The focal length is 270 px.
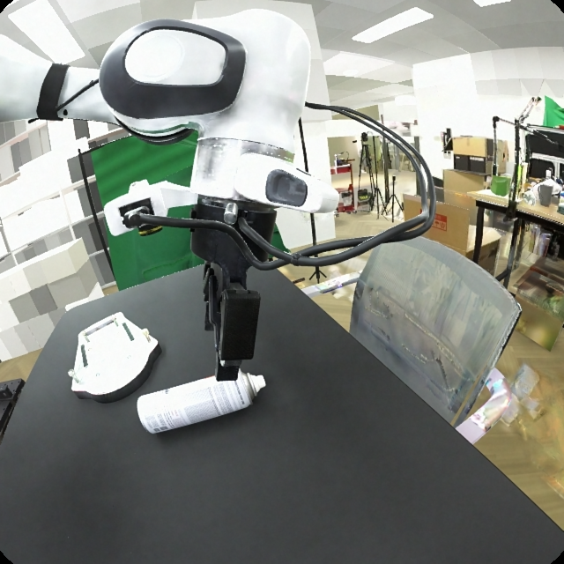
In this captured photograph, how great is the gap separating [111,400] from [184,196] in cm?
35.9

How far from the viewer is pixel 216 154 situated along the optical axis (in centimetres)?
18.3

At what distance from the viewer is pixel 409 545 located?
13.7 cm

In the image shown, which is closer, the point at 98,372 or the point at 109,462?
the point at 109,462

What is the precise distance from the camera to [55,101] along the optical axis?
16.5 centimetres

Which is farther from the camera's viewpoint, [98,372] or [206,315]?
[98,372]

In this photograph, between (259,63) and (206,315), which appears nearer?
(259,63)

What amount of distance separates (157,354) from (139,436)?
172 mm

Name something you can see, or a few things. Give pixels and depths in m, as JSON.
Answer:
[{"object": "white plate", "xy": [113, 346], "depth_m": 0.442}]

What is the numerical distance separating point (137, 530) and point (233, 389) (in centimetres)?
21.2

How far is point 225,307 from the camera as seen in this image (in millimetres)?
194

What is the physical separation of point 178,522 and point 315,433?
0.615ft

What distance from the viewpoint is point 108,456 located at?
0.822ft

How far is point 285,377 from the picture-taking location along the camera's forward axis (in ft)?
1.198

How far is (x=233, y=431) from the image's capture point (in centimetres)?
29.2

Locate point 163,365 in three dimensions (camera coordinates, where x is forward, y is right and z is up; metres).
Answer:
(0.417, -0.204, -0.144)

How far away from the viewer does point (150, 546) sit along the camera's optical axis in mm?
151

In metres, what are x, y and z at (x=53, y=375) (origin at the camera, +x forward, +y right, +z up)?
(0.398, -0.484, -0.199)
